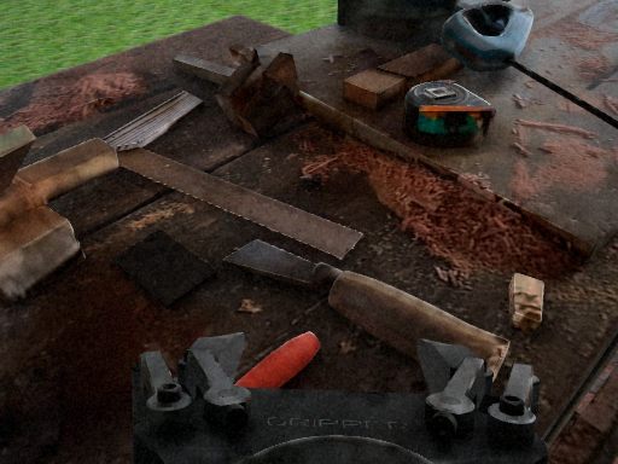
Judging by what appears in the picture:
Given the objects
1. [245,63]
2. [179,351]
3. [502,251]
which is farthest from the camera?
[245,63]

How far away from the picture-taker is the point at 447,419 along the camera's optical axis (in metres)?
0.11

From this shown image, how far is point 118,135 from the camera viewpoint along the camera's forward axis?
0.59m

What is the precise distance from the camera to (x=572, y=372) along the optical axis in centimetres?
35.0

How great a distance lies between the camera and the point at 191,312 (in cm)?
40.0

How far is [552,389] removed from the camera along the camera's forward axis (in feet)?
1.12

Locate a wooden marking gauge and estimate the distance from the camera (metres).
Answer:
(243,102), 0.571 metres

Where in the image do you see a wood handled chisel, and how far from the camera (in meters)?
[383,311], 0.351 meters

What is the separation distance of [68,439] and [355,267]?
0.798 feet

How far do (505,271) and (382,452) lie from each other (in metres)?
0.37

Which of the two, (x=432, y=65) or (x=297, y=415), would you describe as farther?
(x=432, y=65)

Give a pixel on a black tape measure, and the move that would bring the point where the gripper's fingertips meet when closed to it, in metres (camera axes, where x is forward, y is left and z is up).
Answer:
[455, 123], offset (0.273, -0.136, 0.154)

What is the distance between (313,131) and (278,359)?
331 millimetres

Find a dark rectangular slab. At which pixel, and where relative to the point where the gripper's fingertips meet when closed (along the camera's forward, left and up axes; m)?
[178, 264], offset (0.202, 0.121, 0.020)

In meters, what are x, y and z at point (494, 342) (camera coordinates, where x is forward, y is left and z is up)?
(0.322, -0.117, -0.070)

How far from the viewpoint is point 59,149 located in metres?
0.59

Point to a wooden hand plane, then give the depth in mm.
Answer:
(27, 268), 406 mm

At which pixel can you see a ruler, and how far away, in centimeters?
(339, 245), 44.7 centimeters

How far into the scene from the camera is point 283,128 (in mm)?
605

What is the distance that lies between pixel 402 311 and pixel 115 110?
19.05 inches

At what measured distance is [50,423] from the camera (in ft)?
1.09

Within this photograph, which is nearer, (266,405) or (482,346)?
(266,405)

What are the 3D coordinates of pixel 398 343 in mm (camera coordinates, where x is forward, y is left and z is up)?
(348, -62, -76)
